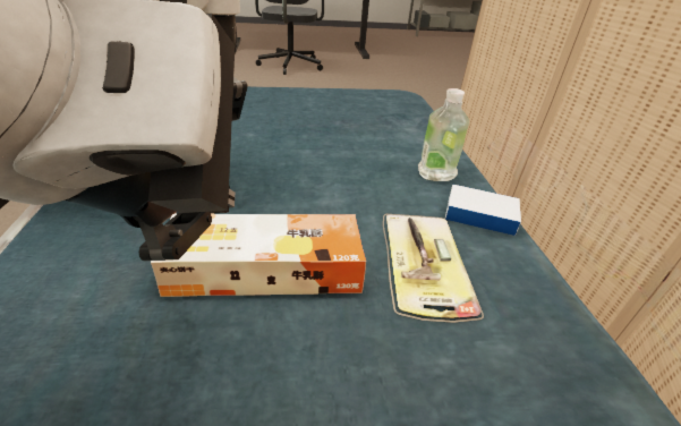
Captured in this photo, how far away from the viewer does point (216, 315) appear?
0.416 meters

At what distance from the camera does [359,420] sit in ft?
1.097

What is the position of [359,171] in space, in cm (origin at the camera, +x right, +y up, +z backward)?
(3.4, 7.3, -69.1)

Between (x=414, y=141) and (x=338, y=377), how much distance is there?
560 mm

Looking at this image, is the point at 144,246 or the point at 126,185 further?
the point at 144,246

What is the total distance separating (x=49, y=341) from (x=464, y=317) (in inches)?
16.81

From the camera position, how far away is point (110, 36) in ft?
0.492

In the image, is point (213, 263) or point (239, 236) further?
point (239, 236)

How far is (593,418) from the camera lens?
34.9 cm

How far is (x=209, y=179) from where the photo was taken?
6.78 inches

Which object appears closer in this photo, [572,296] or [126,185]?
[126,185]

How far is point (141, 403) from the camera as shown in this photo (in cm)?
33.5

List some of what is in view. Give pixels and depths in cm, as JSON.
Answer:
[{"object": "box", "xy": [274, 248], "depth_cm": 43.3}, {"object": "razor", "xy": [426, 238], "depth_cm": 54.0}, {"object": "clear plastic bottle", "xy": [440, 148], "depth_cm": 63.8}]

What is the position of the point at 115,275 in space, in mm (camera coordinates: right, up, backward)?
(-264, -74, -454)

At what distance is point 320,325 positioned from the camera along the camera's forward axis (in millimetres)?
414

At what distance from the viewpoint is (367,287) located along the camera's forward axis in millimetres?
464

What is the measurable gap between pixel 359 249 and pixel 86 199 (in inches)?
11.44

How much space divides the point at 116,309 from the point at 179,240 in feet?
0.722
